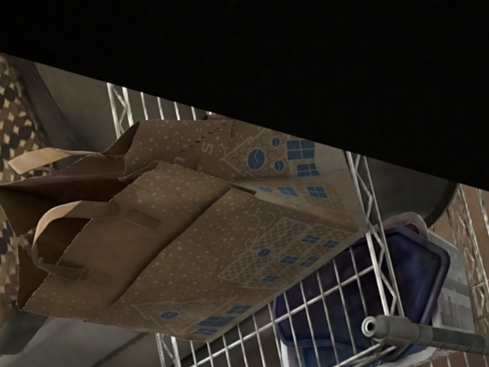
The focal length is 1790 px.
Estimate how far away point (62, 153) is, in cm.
203.5
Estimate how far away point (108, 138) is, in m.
3.399
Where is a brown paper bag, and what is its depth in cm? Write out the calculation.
Position in the image: (176, 210)
Opposite edges: (19, 263), (356, 193)
Span in the image = √((356 − 19)² + (263 − 193)²) = 344 px
Physical span ≈ 42.0 cm
Depth = focal length × physical span / span in the image = 1790 × 42.0 / 344 = 218.5 cm
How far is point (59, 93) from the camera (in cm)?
338.0
